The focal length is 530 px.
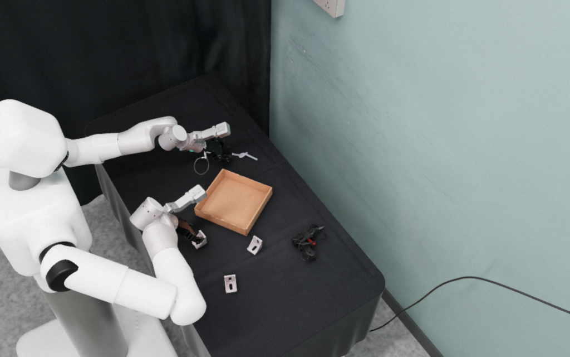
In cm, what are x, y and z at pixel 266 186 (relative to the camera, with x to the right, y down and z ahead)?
(-6.7, 2.7, 187.6)

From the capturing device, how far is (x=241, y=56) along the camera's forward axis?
7.799 ft

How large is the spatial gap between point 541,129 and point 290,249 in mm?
846

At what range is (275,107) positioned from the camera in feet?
8.561

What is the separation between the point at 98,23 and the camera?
82.51 inches

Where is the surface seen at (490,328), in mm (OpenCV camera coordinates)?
(720, 527, 1847)

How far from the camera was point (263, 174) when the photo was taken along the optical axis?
1955 mm

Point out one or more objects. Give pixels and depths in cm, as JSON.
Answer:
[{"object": "brown cardboard box", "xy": [230, 209], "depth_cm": 185.0}]

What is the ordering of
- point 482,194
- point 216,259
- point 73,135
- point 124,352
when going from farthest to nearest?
point 73,135, point 124,352, point 216,259, point 482,194

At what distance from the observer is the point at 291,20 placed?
211.8 centimetres

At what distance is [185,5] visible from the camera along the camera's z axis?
2.194 meters

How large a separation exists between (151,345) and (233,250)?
0.610 metres

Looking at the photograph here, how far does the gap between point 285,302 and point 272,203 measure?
1.265 ft

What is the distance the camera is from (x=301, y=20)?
6.723 feet

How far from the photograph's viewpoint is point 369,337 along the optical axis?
2.343 meters

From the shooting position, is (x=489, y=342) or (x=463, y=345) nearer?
(x=489, y=342)

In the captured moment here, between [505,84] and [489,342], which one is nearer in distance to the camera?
[505,84]

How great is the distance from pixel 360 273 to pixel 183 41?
51.61 inches
